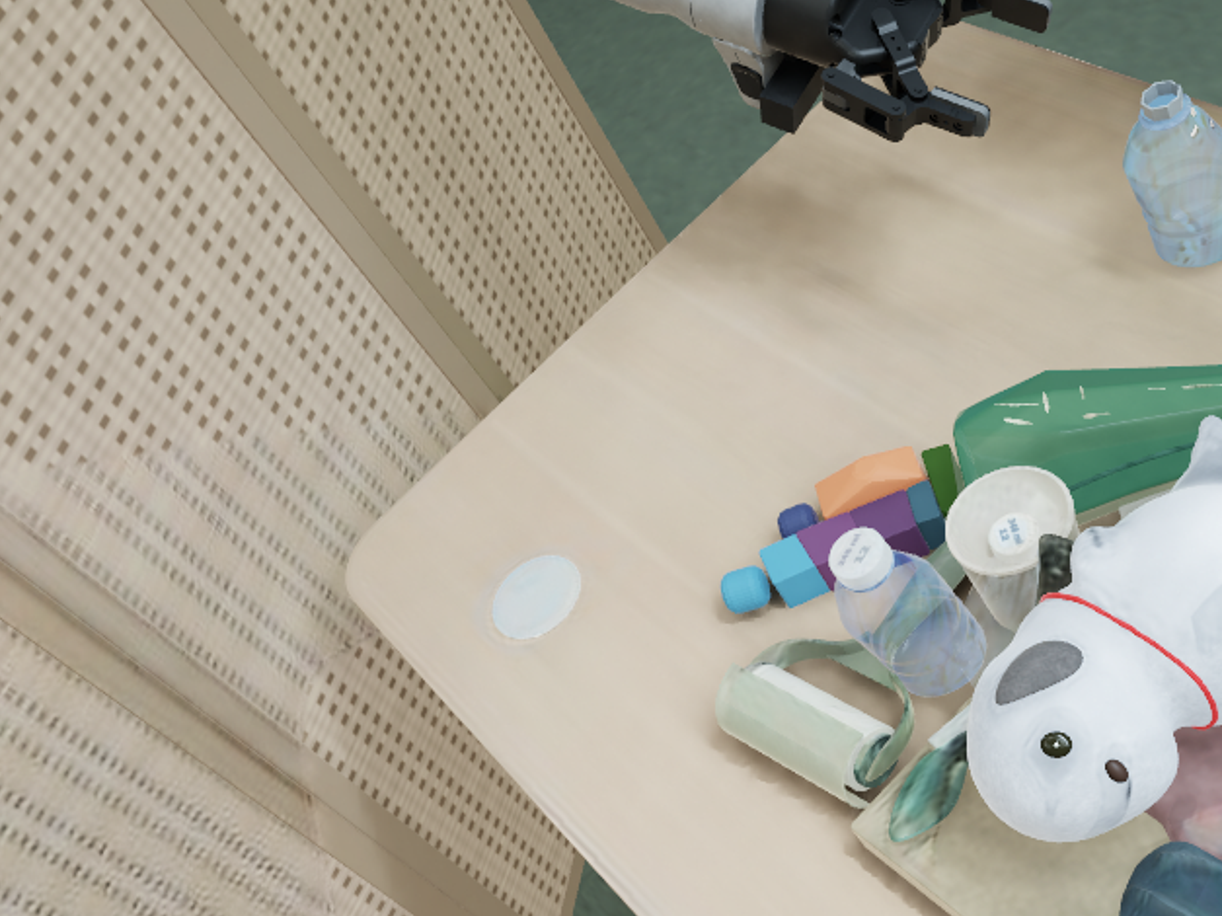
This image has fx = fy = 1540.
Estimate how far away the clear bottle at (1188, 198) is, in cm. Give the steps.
Physical size ~ 12.6 cm
Endpoints: (1151, 85), (1211, 264)
Size in pixels = sqrt((1211 - 1151)**2 + (264 - 85)**2) = 189 px
Depth = focal length * physical size / size in pixels = 1540 * 12.6 / 189 = 102.7 cm
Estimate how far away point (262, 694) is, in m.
1.36
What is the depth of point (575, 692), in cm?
104.9
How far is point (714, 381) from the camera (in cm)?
116.0
